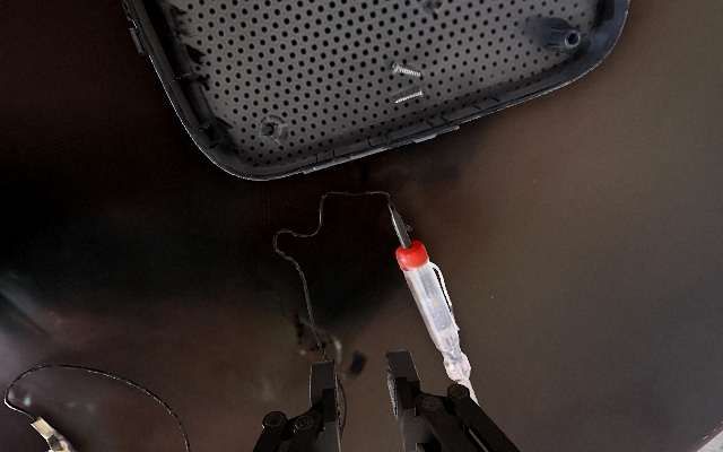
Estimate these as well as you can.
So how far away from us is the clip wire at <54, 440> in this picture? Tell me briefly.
22.7 centimeters, roughly.
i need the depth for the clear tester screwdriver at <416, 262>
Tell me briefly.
About 19.7 centimeters.
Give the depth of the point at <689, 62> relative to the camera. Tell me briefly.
Close to 19.1 centimeters.
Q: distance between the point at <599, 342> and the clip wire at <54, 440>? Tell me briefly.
28.9 centimeters or so.
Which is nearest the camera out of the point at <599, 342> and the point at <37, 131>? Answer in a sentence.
The closer one is the point at <37, 131>.
